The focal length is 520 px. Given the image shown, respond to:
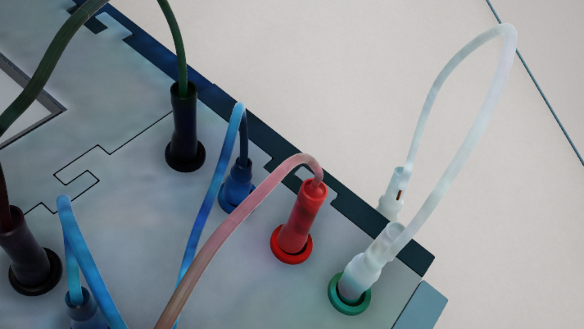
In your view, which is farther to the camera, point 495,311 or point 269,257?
point 495,311

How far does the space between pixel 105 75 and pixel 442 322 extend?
0.185 meters

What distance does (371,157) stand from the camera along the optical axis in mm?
294

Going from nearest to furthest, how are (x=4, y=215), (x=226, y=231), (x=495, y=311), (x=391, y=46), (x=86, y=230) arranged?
(x=226, y=231), (x=4, y=215), (x=86, y=230), (x=495, y=311), (x=391, y=46)

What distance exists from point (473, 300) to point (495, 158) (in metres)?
0.097

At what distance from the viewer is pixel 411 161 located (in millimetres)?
161

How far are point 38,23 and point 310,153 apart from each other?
0.149m

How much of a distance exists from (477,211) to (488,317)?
2.37 inches

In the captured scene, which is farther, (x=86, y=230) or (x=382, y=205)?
(x=382, y=205)

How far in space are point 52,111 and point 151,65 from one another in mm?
39

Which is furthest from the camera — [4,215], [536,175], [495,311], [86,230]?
[536,175]

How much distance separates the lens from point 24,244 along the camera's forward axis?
12.2 centimetres

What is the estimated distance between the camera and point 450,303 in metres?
0.252

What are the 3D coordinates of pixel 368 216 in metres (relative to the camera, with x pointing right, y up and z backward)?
(0.026, -0.017, -0.174)

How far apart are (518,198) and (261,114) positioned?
0.156 m

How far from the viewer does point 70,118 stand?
171 mm

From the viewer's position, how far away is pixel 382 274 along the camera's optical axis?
16.3 centimetres

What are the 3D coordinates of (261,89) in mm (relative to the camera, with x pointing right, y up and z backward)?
(-18, 45, -306)

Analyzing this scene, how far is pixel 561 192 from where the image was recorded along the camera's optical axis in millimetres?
310

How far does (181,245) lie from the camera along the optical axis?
0.505ft

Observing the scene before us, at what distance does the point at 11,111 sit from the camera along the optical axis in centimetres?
8.5

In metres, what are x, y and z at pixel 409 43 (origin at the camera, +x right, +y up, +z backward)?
(0.081, 0.083, -0.359)

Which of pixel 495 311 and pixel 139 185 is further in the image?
pixel 495 311
